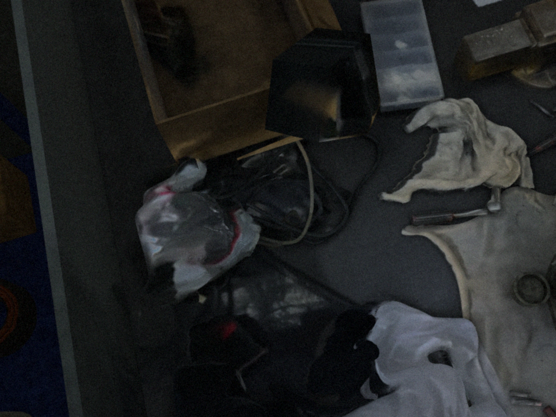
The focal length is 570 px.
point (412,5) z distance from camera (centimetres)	101.0
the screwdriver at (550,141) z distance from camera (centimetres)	93.0
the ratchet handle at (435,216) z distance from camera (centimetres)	89.4
